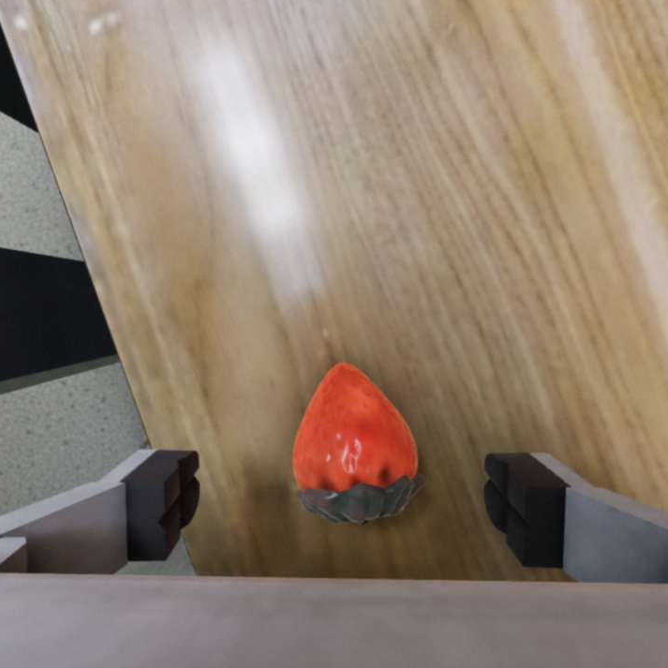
Where along the depth axis is the surface at [165, 317], counting from the camera in centimetres?
Answer: About 12.8cm.
How much distance separates the camera from the surface at [423, 571] in centimetres?
Answer: About 14.0cm.
I'd like the distance from the camera to the surface at [588, 547]. Use centimetres.
Answer: About 6.7cm.
What distance separates the surface at [119, 128] from the surface at [255, 437] in centimetres?
Answer: About 14.0cm.
how far between the surface at [499, 318] and the surface at [423, 571]
Use centimetres.
Answer: About 10.9cm.
Work out how far the surface at [499, 318] is from the camera's viewpoint. Use centimetres.
Answer: About 12.7cm.
distance camera the surface at [119, 128]
Use centimetres.
Answer: About 11.9cm.
How far does the surface at [255, 437] lie from the point of view of this shot in centimetres?
Answer: About 13.4cm.
